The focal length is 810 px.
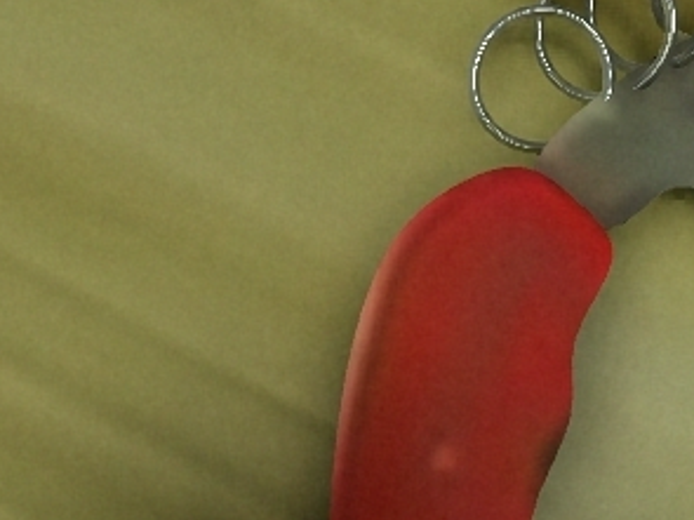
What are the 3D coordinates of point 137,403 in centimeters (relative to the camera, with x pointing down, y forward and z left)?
(2.3, 13.2, 3.2)

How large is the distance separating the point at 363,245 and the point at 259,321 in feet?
0.068

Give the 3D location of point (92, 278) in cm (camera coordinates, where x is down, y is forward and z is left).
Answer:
(0.3, 13.8, 4.0)

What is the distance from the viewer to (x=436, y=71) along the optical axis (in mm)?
141

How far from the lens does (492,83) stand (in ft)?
0.458

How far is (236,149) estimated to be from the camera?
141 mm

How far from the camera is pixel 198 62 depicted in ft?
0.479

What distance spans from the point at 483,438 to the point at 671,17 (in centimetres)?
7.2

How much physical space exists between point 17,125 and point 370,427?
0.080 meters

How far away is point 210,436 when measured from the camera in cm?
12.9

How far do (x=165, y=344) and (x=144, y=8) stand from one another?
0.060 metres

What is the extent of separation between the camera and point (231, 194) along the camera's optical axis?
13.9cm

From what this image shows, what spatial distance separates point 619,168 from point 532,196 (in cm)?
1.6

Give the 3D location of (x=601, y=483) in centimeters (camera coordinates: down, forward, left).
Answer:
(3.5, 12.1, -3.9)

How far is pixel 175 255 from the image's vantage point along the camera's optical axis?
0.138 metres

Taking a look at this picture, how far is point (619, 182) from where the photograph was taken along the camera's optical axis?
0.127 m

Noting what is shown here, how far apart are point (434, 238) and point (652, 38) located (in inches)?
2.19

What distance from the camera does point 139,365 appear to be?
0.438 ft
